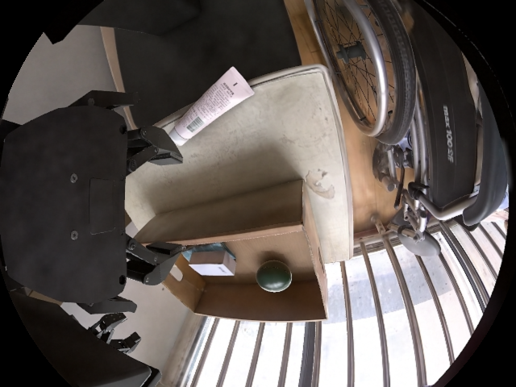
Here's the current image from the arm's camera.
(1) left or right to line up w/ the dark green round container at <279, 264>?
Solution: right
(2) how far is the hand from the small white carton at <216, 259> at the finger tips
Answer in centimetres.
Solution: 23.2 centimetres
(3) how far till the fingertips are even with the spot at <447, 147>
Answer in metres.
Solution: 0.044 metres
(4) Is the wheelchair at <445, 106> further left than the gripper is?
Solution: no
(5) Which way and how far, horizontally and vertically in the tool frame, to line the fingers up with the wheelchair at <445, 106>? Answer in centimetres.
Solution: 34.9 centimetres to the right and 13.3 centimetres up
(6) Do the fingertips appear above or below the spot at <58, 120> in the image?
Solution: below
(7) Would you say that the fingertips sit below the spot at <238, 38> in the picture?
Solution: yes
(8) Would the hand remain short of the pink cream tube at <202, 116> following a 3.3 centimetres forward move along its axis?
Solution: yes
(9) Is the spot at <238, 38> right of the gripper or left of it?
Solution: right
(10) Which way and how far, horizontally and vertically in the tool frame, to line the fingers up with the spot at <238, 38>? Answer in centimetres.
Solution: 1.6 centimetres to the right and 39.5 centimetres up
